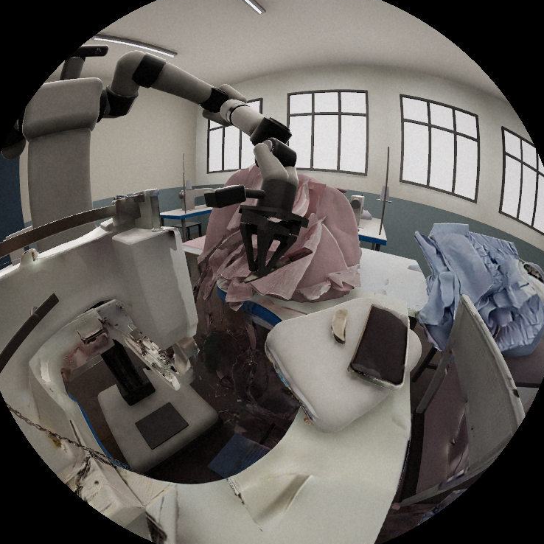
If you stretched a string from the black smartphone near (382, 365) straight to the white sewing machine near (45, 291), how long would it be?
A. 0.377 meters B. 0.606 meters
A

Find the depth of the white sewing machine near (45, 291).
A. 0.099 meters B. 0.046 meters
A

From where this photo was taken, how far away is the black smartphone near (382, 365)?
A. 0.213 meters B. 0.327 meters C. 0.139 meters D. 0.091 meters
A

